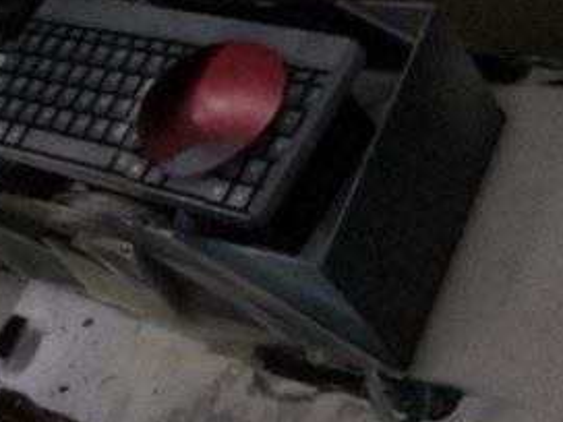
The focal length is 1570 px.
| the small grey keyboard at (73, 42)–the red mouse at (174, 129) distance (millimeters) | 169 |
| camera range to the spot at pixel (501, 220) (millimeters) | 966 |
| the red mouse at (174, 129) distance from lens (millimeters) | 927 |
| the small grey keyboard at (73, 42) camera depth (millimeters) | 1061 |
